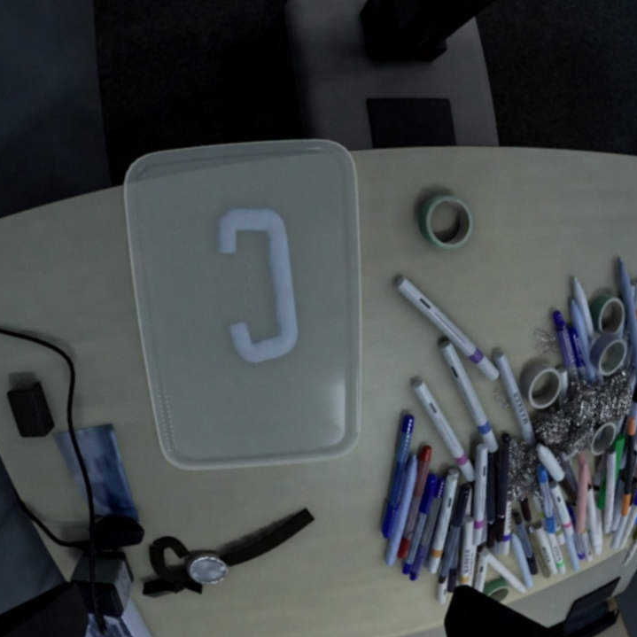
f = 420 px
the translucent box lid located at 288,252 distance from the tape roll located at 553,376 (millimetres): 295
the wristwatch located at 200,567 distance to camera (millimetres): 377
the black pen located at 504,464 depth value (millimetres): 383
range to the translucent box lid located at 288,252 (millimetres): 323
more remote of pixel 619,571 and the tape roll located at 553,376: pixel 619,571
depth separation pixel 504,436 to pixel 288,101 (millimetres): 592
pixel 436,130 distance to camera (millimetres): 866
